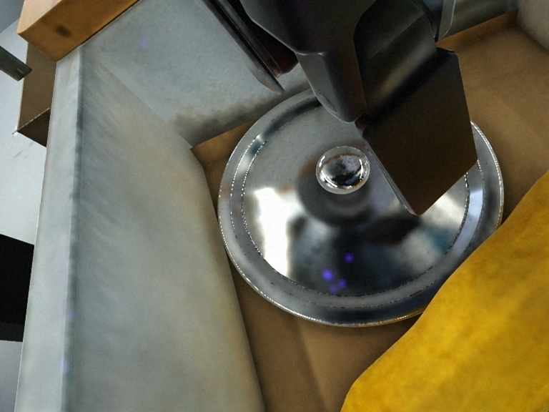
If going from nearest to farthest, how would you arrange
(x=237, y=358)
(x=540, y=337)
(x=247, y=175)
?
(x=540, y=337)
(x=237, y=358)
(x=247, y=175)

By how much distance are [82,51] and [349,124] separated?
0.097m

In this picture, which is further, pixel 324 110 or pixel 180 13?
pixel 324 110

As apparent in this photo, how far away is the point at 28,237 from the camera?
1.119 metres

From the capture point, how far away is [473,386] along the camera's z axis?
69 mm

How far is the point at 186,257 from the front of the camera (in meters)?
0.108

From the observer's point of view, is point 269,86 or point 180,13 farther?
point 180,13

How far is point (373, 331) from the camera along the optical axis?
10.4 centimetres

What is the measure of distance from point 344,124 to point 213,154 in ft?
0.198

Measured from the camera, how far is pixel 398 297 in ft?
0.338

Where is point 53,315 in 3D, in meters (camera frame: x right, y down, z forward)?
(-0.041, 0.020, 0.063)

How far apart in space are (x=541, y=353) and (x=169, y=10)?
0.134m

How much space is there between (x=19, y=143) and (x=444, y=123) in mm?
1802

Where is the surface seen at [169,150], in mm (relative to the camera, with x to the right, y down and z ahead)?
(-41, -22, 135)

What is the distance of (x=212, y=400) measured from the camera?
86 mm

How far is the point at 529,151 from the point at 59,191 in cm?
14.5

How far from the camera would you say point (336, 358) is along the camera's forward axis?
10.4 cm

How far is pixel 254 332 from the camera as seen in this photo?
0.389 ft

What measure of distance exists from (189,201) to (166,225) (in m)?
0.025

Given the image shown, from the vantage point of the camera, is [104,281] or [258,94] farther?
[258,94]

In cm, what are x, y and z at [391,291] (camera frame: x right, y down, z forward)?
(3.6, 2.6, 10.6)

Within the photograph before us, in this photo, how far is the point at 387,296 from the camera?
0.105 m

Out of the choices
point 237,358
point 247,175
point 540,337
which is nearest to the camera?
point 540,337
